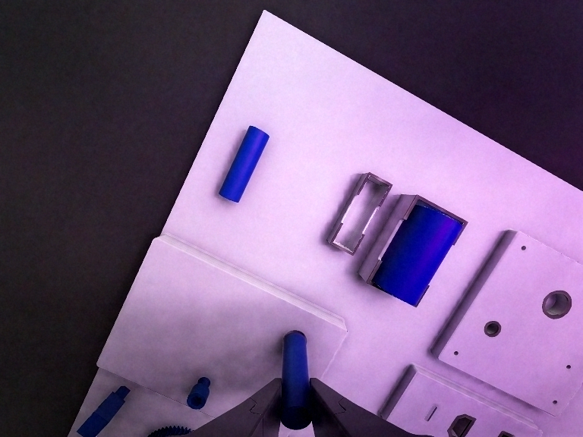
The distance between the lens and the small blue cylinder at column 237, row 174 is 0.150 m.
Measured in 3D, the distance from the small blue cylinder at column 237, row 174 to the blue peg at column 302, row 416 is 0.137 m.
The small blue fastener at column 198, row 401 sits 0.158 m from the camera.
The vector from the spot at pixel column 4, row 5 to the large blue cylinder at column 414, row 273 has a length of 0.320 m.
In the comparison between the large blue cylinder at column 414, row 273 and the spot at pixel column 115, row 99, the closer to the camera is the large blue cylinder at column 414, row 273.
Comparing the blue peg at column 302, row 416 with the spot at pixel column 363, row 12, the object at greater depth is the spot at pixel column 363, row 12.
